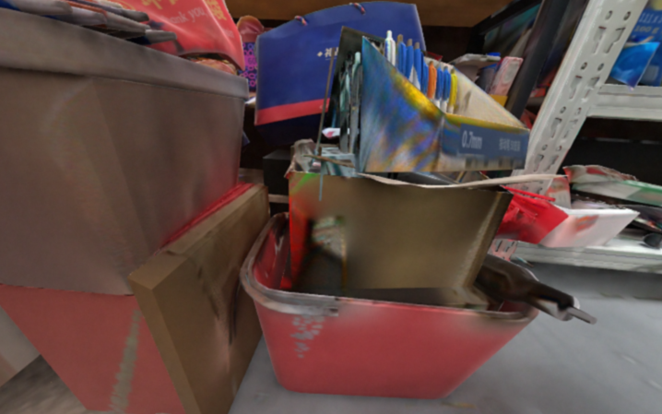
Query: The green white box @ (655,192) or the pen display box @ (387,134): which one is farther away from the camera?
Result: The green white box
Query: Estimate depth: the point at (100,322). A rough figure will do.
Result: About 9 inches
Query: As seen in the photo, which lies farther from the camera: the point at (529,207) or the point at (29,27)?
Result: The point at (529,207)
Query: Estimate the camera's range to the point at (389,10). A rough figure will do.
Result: About 15 inches
